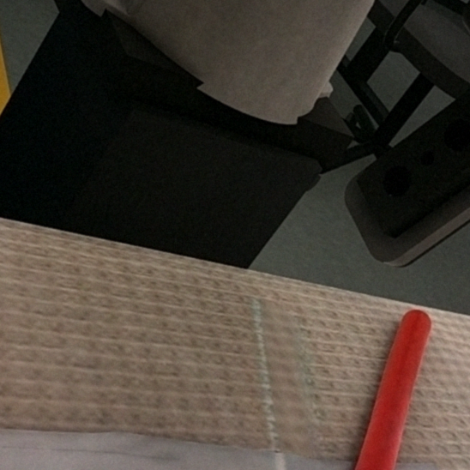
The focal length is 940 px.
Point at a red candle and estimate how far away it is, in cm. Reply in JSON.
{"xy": [406, 364], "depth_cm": 44.0}
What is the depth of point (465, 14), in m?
0.175
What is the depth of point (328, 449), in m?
0.378
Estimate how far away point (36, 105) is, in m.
0.603
